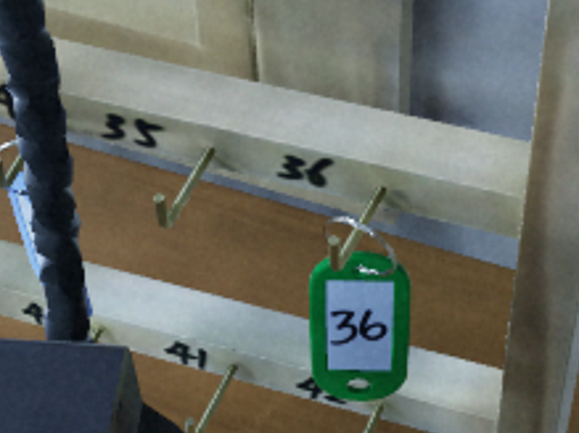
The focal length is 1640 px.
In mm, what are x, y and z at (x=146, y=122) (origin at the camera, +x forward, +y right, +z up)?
(361, -31, 21)

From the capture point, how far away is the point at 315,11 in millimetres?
604

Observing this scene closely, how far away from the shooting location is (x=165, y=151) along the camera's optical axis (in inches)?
14.46

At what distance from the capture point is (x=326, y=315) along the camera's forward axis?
0.37 metres

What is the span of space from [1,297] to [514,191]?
162 mm

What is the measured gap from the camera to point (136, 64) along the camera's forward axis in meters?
0.37

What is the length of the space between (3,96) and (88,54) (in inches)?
0.85

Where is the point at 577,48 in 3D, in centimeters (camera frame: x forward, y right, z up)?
(29.6, 5.1, 3.0)

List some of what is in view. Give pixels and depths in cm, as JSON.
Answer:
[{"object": "green tag", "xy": [355, 320], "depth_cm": 36.7}]

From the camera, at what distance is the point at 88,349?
27.0 centimetres

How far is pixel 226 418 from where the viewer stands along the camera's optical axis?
0.64 metres

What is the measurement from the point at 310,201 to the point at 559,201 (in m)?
0.39

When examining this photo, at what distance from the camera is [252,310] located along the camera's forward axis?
43.1 centimetres

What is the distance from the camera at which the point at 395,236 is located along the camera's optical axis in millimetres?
697
